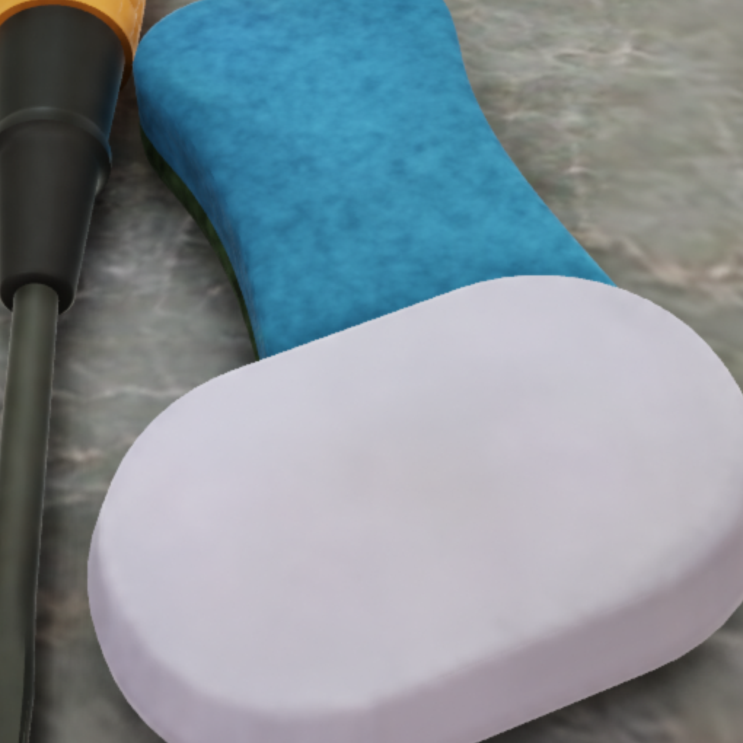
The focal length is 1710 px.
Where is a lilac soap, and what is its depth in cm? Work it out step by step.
Pixel: (469, 455)
Edges: (346, 329), (506, 729)
Size in pixels = √((506 - 346)² + (729 - 329)²) = 431 px
True size ≈ 3.8 cm
Depth = focal length · true size / size in pixels = 1710 · 3.8 / 431 = 15.1 cm
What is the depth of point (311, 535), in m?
0.14
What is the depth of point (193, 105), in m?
0.20
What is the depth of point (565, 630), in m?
0.13
